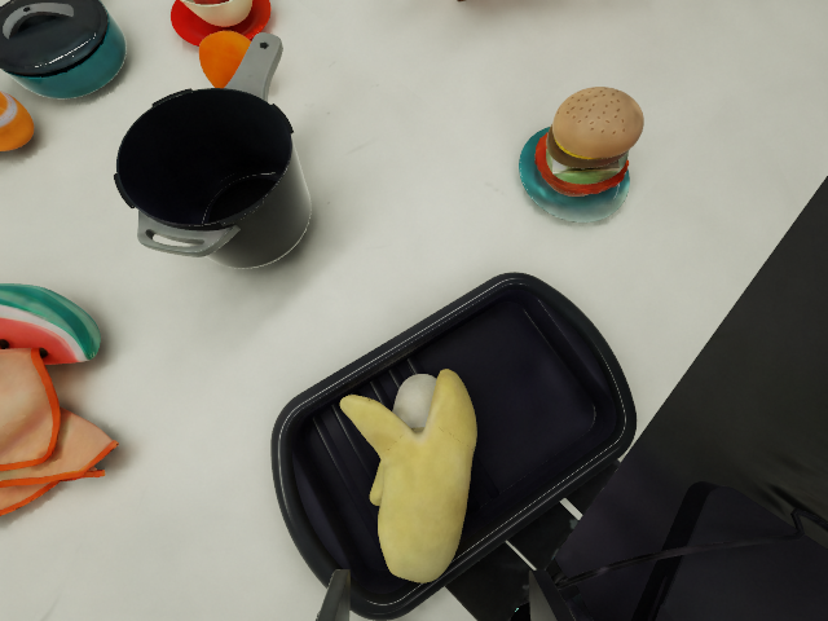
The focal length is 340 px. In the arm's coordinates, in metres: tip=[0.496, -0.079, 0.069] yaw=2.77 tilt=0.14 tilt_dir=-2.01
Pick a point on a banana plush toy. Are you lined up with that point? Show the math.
Banana plush toy: pixel (422, 475)
Spot straight below the gripper: (431, 535)
Offset right in the picture ≈ -0.005 m
Offset up in the picture ≈ 0.032 m
Picture right, in the arm's axes = (cos(yaw), sin(yaw)) = (cos(2.77), sin(2.77)) = (-0.932, 0.363)
Picture up, in the arm's axes = (-sin(yaw), cos(yaw)) = (-0.363, -0.932)
Move = offset right · picture right + offset up · picture up = -0.005 · (-0.932, 0.363) + 0.032 · (-0.363, -0.932) = (-0.007, -0.032) m
Goal = tip + move = (0.496, -0.079) + (-0.007, -0.032) = (0.489, -0.111) m
Distance to move = √((-0.007)² + (-0.032)²) = 0.033 m
Lined up (within 0.02 m)? 0.033 ≥ 0.02, so no
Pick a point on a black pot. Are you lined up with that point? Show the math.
Black pot: pixel (247, 172)
Spot straight below the gripper: (431, 535)
Offset right in the picture ≈ -0.165 m
Offset up in the picture ≈ 0.281 m
Picture right, in the arm's axes = (cos(yaw), sin(yaw)) = (cos(2.77), sin(2.77)) = (-0.932, 0.363)
Picture up, in the arm's axes = (-sin(yaw), cos(yaw)) = (-0.363, -0.932)
Move = offset right · picture right + offset up · picture up = -0.165 · (-0.932, 0.363) + 0.281 · (-0.363, -0.932) = (0.052, -0.322) m
Goal = tip + move = (0.496, -0.079) + (0.052, -0.322) = (0.548, -0.401) m
Distance to move = √(0.052² + (-0.322)²) = 0.326 m
Lined up (within 0.02 m)? 0.326 ≥ 0.02, so no
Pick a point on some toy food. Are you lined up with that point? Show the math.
Toy food: pixel (598, 175)
Spot straight below the gripper: (431, 535)
Offset right in the picture ≈ 0.144 m
Offset up in the picture ≈ 0.257 m
Picture right, in the arm's axes = (cos(yaw), sin(yaw)) = (cos(2.77), sin(2.77)) = (-0.932, 0.363)
Picture up, in the arm's axes = (-sin(yaw), cos(yaw)) = (-0.363, -0.932)
Move = offset right · picture right + offset up · picture up = 0.144 · (-0.932, 0.363) + 0.257 · (-0.363, -0.932) = (-0.227, -0.187) m
Goal = tip + move = (0.496, -0.079) + (-0.227, -0.187) = (0.269, -0.266) m
Distance to move = √((-0.227)² + (-0.187)²) = 0.294 m
Lined up (within 0.02 m)? 0.294 ≥ 0.02, so no
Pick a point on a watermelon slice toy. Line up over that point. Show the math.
Watermelon slice toy: pixel (53, 331)
Spot straight below the gripper: (431, 535)
Offset right in the picture ≈ -0.271 m
Offset up in the picture ≈ 0.123 m
Picture right, in the arm's axes = (cos(yaw), sin(yaw)) = (cos(2.77), sin(2.77)) = (-0.932, 0.363)
Picture up, in the arm's axes = (-sin(yaw), cos(yaw)) = (-0.363, -0.932)
Move = offset right · picture right + offset up · picture up = -0.271 · (-0.932, 0.363) + 0.123 · (-0.363, -0.932) = (0.208, -0.213) m
Goal = tip + move = (0.496, -0.079) + (0.208, -0.213) = (0.704, -0.292) m
Distance to move = √(0.208² + (-0.213)²) = 0.298 m
Lined up before moving (within 0.02 m)? 0.298 ≥ 0.02, so no
